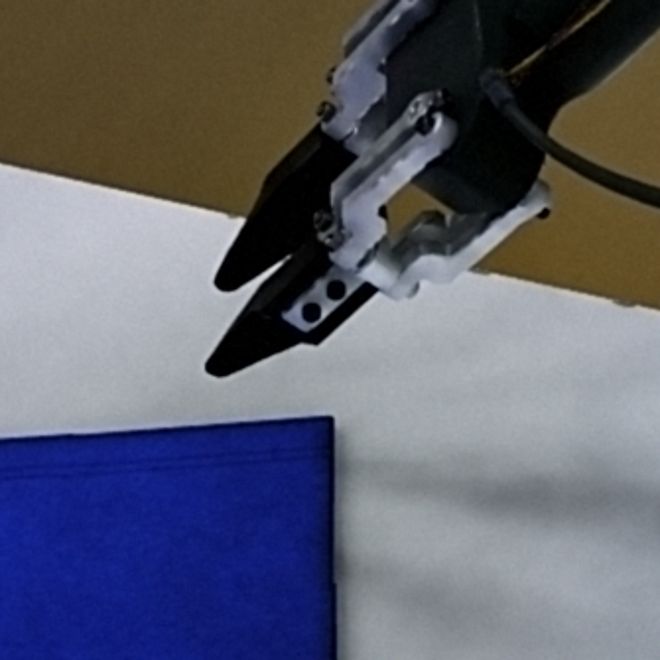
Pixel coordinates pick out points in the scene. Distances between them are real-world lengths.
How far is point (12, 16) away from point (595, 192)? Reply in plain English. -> From point (12, 16) to point (595, 192) it is 55.5 centimetres.
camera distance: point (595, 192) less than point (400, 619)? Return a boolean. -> False
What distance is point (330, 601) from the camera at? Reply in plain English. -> Point (330, 601) is at a depth of 79.5 centimetres.
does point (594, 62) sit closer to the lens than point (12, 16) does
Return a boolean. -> True
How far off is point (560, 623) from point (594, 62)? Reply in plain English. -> The Euclidean distance from point (594, 62) to point (560, 623) measures 15.5 centimetres.
